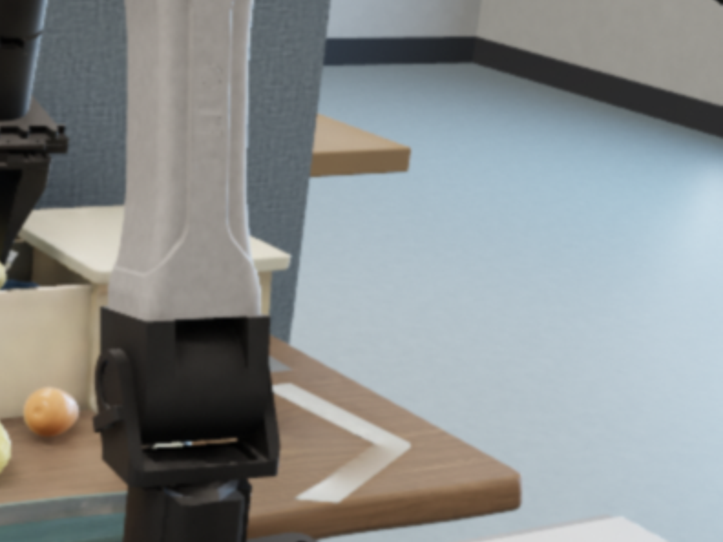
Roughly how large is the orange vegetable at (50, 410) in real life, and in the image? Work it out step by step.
Physical size: about 3.2 cm
Edges: (31, 430), (67, 394)
Size in the image = sqrt((67 - 31)^2 + (430 - 394)^2) = 51 px
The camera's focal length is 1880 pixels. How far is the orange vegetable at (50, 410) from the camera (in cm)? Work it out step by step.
Distance from the camera = focal length * physical size / size in the image = 1880 * 3.2 / 51 = 118.0 cm
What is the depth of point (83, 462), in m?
1.17
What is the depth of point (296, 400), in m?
1.31
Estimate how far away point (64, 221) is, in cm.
131.1
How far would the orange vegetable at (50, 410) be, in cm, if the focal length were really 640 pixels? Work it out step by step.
Distance from the camera = focal length * physical size / size in the image = 640 * 3.2 / 51 = 40.2 cm
